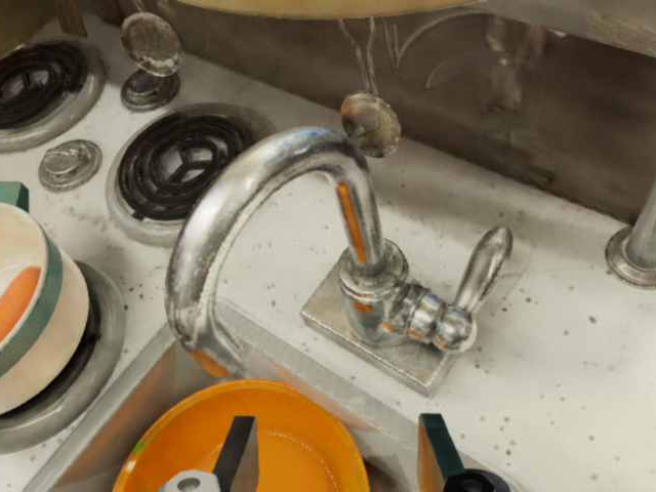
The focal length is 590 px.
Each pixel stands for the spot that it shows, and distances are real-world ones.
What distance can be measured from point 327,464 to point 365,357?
9.1 centimetres

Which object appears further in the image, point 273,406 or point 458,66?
point 273,406

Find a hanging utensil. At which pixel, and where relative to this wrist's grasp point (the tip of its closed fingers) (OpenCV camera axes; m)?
[148, 52], offset (-0.134, -0.199, 0.254)

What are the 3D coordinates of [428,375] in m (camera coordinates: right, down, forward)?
(0.055, 0.070, 0.318)

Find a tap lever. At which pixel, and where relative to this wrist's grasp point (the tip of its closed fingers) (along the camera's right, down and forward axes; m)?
(486,270), offset (0.079, -0.046, 0.125)

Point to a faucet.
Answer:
(214, 346)

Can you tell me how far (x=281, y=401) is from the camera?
387mm

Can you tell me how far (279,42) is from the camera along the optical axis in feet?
1.441

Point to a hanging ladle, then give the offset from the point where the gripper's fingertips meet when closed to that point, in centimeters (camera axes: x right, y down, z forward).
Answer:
(368,111), offset (2.0, -13.5, 15.4)

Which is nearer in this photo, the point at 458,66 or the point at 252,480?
the point at 252,480

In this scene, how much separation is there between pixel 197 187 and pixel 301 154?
0.823 feet

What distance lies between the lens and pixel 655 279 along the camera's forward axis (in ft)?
1.097

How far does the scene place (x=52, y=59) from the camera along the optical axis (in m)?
0.543

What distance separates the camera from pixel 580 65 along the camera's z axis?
29.3 cm

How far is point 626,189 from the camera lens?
0.339 meters

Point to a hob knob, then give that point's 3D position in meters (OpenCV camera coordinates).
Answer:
[70,159], at (-0.203, -0.068, 0.470)

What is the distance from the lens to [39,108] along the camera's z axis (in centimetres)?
50.6

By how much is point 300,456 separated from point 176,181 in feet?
0.712

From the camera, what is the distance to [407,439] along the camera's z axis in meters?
0.318

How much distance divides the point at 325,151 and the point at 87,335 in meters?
0.247

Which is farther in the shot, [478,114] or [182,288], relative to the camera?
[478,114]

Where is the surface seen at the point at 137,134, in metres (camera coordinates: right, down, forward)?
(-0.151, -0.088, 0.474)
